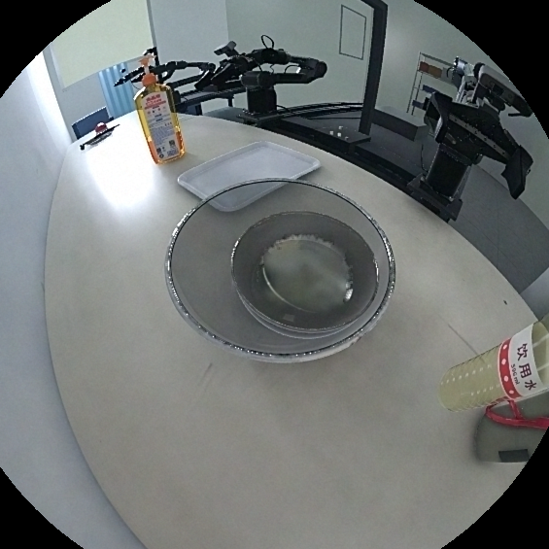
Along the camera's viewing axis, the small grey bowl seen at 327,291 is 21.6 centimeters out.
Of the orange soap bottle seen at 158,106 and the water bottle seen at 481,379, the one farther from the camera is the orange soap bottle.
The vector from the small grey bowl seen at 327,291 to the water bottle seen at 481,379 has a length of 18.0 centimeters.
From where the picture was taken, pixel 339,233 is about 23.3 centimeters away.
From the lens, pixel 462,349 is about 20.8 centimeters away.
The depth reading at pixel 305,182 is 25.6 centimeters.
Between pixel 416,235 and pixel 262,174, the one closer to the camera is pixel 416,235.
